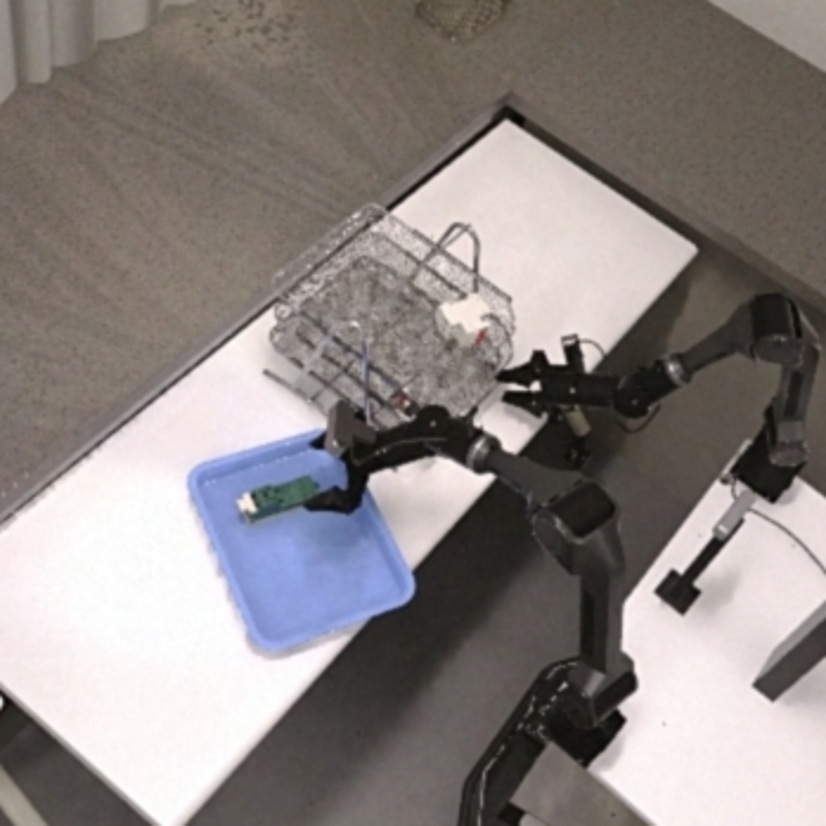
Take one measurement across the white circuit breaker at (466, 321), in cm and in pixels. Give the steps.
Actual size: about 8.2 cm
Edge pixels: (440, 331), (489, 314)
Apparent size = sqrt((489 - 440)^2 + (331 - 314)^2) = 52 px
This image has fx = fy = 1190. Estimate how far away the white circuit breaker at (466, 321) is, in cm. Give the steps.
Distance = focal length * actual size / apparent size = 1190 * 8.2 / 52 = 187.7 cm
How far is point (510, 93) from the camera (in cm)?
239.9
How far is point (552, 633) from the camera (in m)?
2.679
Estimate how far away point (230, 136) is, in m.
2.132
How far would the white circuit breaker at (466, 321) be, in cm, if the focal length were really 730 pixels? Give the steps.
Distance = focal length * actual size / apparent size = 730 * 8.2 / 52 = 115.1 cm
